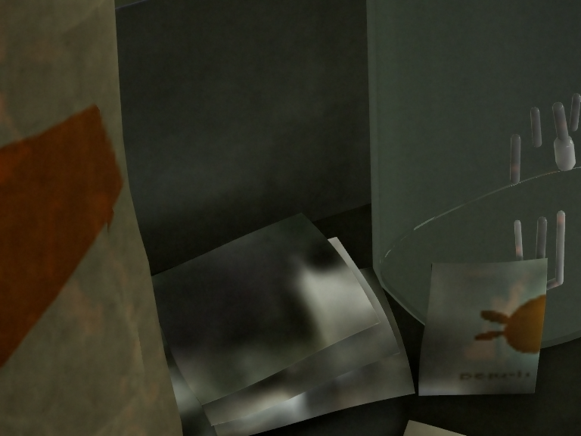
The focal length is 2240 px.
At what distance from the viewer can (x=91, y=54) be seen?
1.301 feet

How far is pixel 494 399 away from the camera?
63.9cm

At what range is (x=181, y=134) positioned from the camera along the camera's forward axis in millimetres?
647

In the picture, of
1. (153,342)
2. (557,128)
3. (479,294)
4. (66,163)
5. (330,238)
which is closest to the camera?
(66,163)

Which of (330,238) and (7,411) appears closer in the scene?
(7,411)

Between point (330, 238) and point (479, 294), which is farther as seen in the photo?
point (330, 238)

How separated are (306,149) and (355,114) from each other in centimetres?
1.8

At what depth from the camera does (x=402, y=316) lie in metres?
0.66

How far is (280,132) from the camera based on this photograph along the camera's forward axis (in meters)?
0.66

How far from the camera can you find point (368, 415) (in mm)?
635

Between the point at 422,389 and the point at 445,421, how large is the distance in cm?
1.2

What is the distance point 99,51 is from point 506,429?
0.27 metres

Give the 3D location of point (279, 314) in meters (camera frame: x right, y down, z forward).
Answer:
(-0.003, 0.027, 0.631)

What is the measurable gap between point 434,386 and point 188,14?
0.13 meters

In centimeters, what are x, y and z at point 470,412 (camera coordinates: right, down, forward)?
(5.1, 5.5, 63.5)

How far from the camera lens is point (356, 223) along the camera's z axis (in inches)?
27.28

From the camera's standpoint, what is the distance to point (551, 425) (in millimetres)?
631
